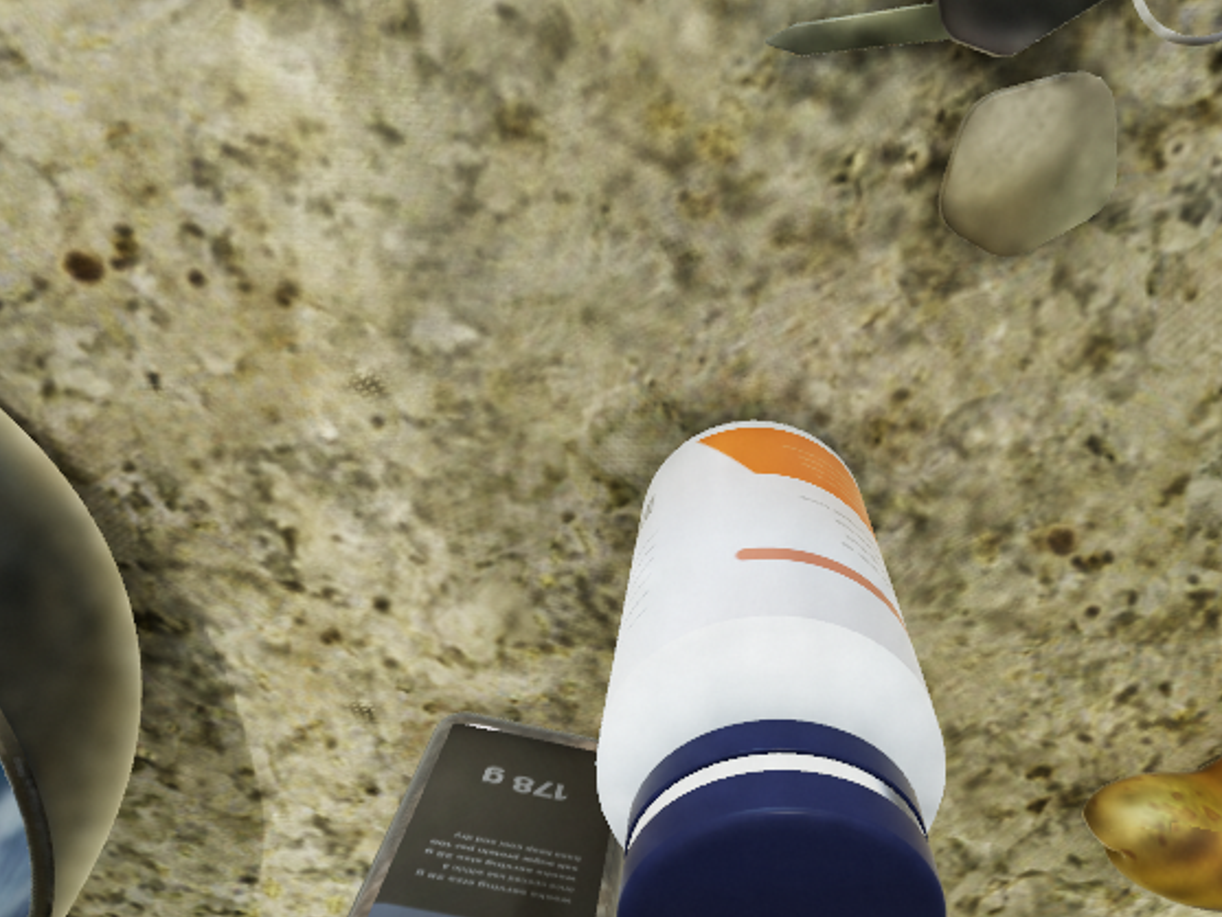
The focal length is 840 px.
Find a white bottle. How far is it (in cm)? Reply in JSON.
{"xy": [731, 602], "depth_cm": 11.6}
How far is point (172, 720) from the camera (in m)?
0.217
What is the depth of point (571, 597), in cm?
20.1
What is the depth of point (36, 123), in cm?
15.8
